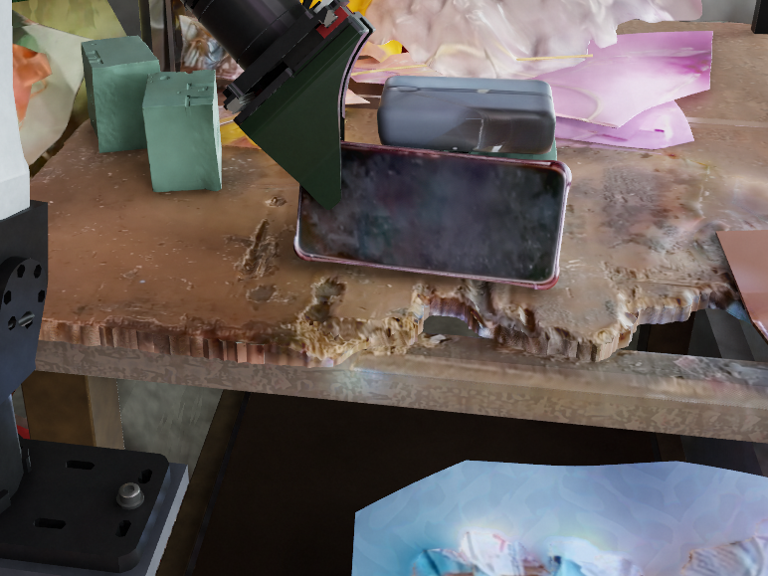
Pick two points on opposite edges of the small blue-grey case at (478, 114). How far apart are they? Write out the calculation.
True span ≈ 11.3 cm
Endpoints: (378, 110), (554, 118)
Span in the image = √((554 − 378)² + (118 − 110)²) = 176 px
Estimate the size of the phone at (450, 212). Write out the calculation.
True span ≈ 17.1 cm
Endpoints: (298, 194), (562, 226)
Span in the image = √((562 − 298)² + (226 − 194)²) = 266 px
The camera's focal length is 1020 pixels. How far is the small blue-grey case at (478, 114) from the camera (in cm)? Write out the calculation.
Distance = focal length × true span ÷ span in the image = 1020 × 11.3 ÷ 176 = 65.5 cm
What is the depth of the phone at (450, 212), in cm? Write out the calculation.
Distance = focal length × true span ÷ span in the image = 1020 × 17.1 ÷ 266 = 65.6 cm
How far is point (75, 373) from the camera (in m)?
0.679
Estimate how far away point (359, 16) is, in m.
0.657
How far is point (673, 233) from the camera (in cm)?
72.6
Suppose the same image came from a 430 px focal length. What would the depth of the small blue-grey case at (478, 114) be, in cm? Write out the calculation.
Distance = focal length × true span ÷ span in the image = 430 × 11.3 ÷ 176 = 27.6 cm
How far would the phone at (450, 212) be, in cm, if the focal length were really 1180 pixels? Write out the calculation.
Distance = focal length × true span ÷ span in the image = 1180 × 17.1 ÷ 266 = 75.9 cm
